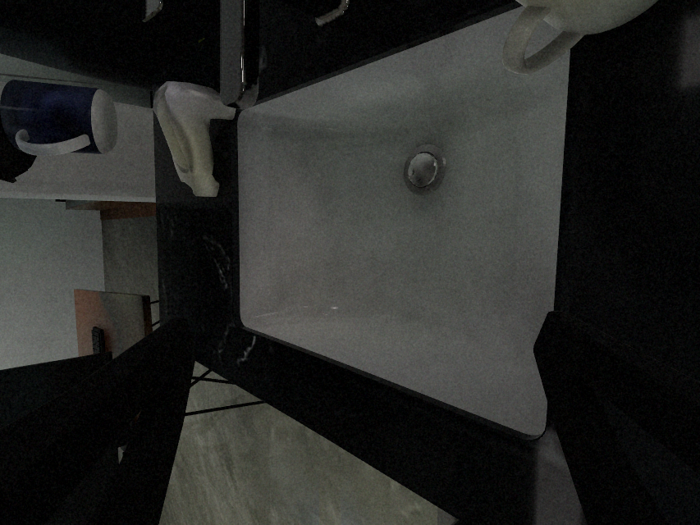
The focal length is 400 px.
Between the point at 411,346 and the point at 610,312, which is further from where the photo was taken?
the point at 411,346

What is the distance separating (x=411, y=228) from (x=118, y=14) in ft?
3.679

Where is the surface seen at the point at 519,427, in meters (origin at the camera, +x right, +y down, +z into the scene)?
(0.129, 0.127, 0.315)

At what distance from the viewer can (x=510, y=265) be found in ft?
1.403

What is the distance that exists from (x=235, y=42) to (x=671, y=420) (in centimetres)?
34.8

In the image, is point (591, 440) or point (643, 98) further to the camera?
point (643, 98)

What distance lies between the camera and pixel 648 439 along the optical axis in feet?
0.781

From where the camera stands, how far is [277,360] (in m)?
0.499

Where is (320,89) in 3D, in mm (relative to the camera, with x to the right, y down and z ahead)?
(-34, -197, 456)

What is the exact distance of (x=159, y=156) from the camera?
73.5 cm

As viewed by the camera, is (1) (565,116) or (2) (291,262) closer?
(1) (565,116)

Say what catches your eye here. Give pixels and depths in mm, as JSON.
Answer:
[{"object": "chrome tap", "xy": [243, 69], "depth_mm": 311}, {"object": "navy mug", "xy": [81, 120], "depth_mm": 430}]

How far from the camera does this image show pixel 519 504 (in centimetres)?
29.4

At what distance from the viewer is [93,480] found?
126.3 cm

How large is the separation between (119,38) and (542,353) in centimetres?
141.6

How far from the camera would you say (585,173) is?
252 mm

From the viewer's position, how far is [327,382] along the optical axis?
435mm

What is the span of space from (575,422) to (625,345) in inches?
0.81
